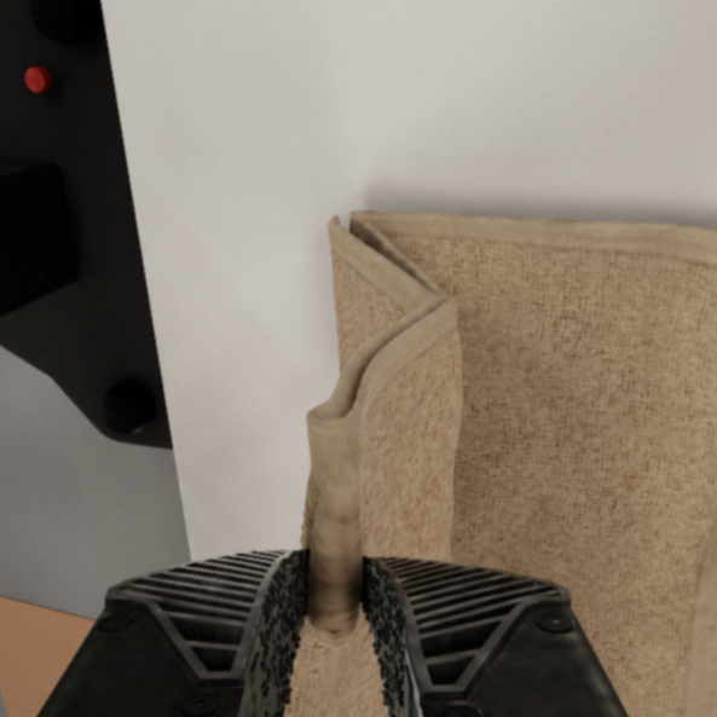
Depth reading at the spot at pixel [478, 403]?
Around 32.7 cm.
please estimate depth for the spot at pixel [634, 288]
Looks like 29.5 cm.
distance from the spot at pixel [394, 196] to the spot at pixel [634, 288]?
They're about 10.1 cm apart.
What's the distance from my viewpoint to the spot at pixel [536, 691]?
Estimated at 9.5 cm.
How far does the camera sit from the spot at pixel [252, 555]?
The depth is 14.1 cm.
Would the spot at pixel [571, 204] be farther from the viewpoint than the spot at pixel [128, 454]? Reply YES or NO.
NO
